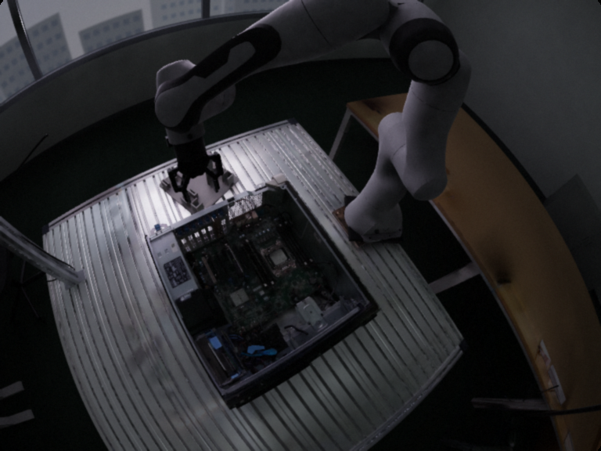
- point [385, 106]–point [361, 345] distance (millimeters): 1384
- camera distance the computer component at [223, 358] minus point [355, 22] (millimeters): 206
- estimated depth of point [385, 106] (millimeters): 1449
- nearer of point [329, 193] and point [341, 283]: point [341, 283]
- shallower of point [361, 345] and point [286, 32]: point [286, 32]
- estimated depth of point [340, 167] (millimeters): 2139
